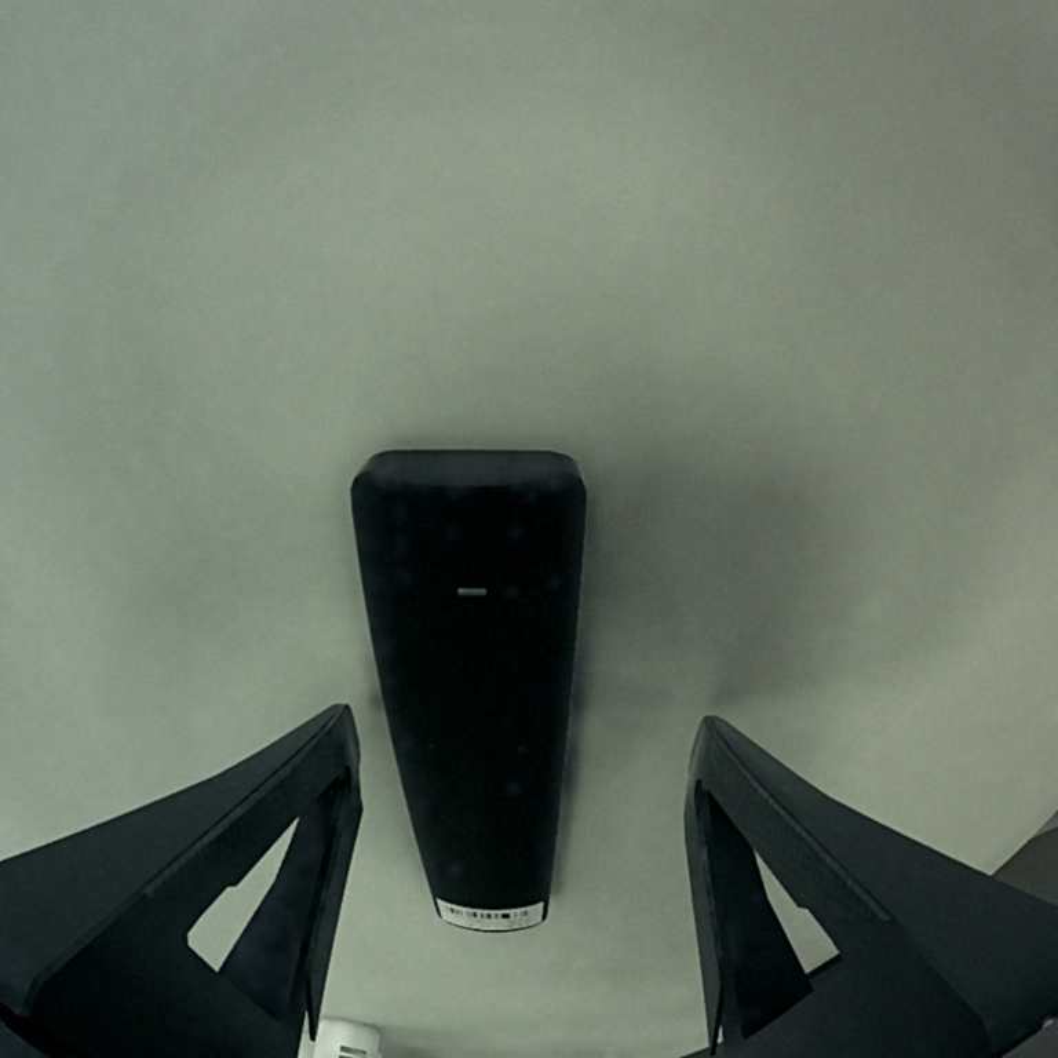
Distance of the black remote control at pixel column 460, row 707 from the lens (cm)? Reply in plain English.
Its depth is about 8.7 centimeters.

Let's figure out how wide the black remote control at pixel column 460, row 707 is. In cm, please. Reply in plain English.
Just about 3.4 centimeters.

